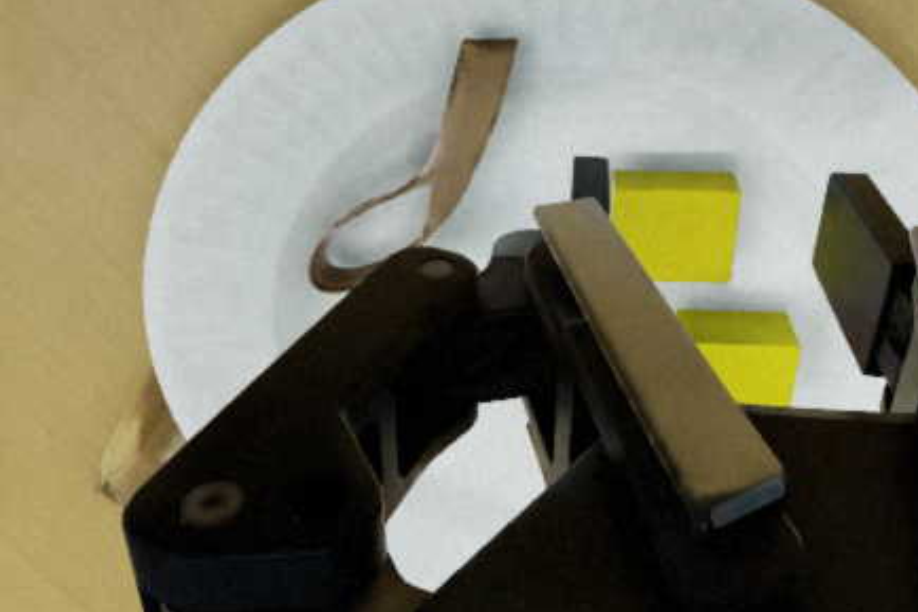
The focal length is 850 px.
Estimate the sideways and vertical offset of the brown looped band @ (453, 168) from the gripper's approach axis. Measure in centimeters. left 5.8 and down 1.0
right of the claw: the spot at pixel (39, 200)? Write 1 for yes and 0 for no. 0
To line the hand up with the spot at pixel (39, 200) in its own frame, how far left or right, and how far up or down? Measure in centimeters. left 17.8 and down 2.9
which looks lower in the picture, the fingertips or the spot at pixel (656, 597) the spot at pixel (656, 597)
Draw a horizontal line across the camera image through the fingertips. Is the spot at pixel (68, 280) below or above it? below
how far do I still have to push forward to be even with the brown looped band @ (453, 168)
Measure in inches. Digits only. 1.5
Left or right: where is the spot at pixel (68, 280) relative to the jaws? left
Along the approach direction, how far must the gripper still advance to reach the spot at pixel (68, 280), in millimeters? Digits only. 52
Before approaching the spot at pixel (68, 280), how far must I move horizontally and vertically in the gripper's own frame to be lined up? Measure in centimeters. left 17.6 and down 5.5
